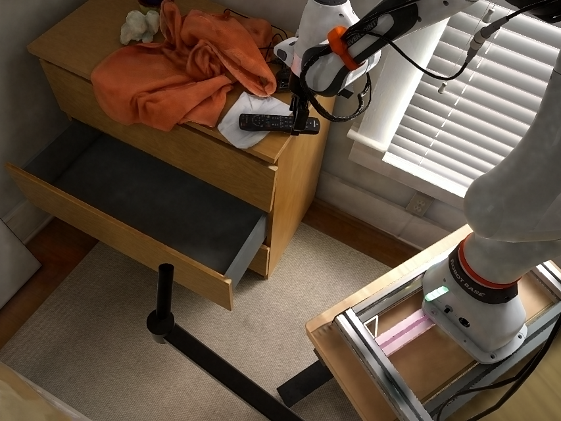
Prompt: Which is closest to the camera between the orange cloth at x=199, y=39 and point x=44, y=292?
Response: the orange cloth at x=199, y=39

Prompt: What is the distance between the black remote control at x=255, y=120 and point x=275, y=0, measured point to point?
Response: 1.5 ft

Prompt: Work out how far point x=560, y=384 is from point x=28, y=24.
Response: 5.5 ft

